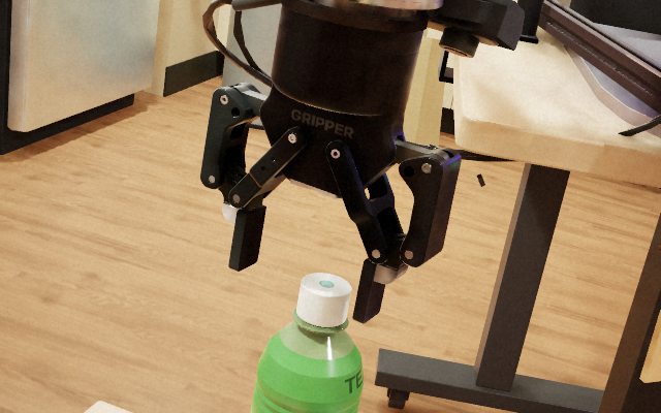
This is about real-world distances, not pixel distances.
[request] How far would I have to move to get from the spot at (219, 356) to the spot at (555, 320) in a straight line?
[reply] around 0.77 meters
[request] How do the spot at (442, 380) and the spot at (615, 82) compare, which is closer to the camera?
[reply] the spot at (615, 82)
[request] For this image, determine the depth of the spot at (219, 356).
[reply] around 1.70 meters
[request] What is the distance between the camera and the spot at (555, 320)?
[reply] around 2.05 meters
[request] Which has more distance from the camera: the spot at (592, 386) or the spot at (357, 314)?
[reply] the spot at (592, 386)
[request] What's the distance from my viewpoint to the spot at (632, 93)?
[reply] around 0.76 meters
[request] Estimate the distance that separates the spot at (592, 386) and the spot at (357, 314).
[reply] around 1.41 meters
